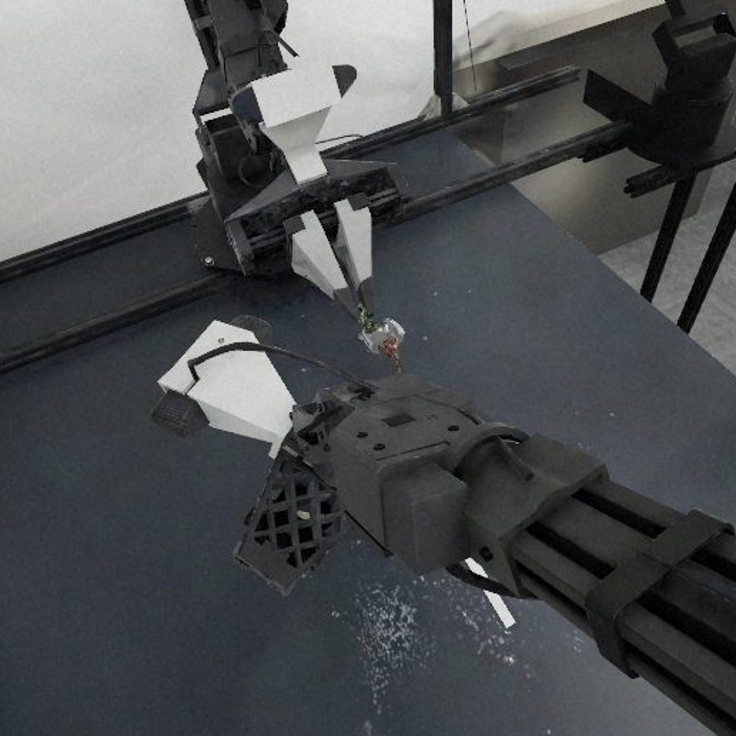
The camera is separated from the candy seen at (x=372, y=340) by 49.9cm.
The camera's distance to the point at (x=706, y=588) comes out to 14.5cm.
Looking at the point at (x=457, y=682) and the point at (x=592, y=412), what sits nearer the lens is the point at (x=457, y=682).
